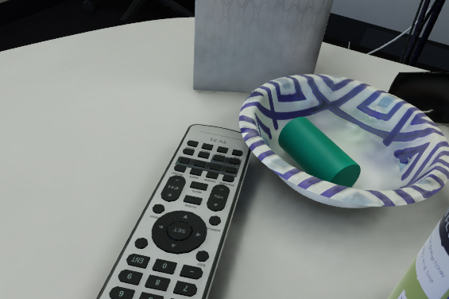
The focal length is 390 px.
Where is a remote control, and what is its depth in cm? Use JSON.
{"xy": [203, 175], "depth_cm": 24.7}
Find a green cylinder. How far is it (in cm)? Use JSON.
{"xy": [332, 158], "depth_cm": 26.1}
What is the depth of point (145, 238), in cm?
20.9
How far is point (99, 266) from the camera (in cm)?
21.6
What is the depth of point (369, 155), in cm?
31.7
